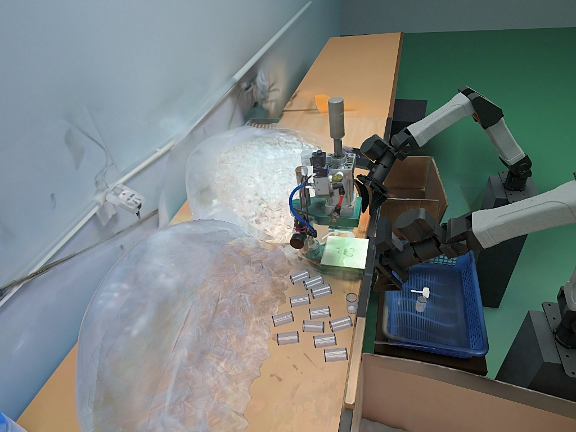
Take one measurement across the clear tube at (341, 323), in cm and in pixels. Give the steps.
True size ≈ 6.2 cm
Endpoints: (330, 327), (351, 320)
Size in the image = sqrt((351 - 330)^2 + (327 - 320)^2) = 22 px
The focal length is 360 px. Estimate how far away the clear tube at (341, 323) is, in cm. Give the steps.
Distance from the camera = focal length * true size / size in the image = 360 * 6.2 / 22 = 101.5 cm
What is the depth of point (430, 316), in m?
1.156
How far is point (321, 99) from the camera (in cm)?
195.1
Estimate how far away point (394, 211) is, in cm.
144.8
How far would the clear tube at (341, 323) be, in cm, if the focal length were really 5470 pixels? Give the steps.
Distance from the camera = focal length * true size / size in the image = 5470 * 6.2 / 22 = 1541.5 cm
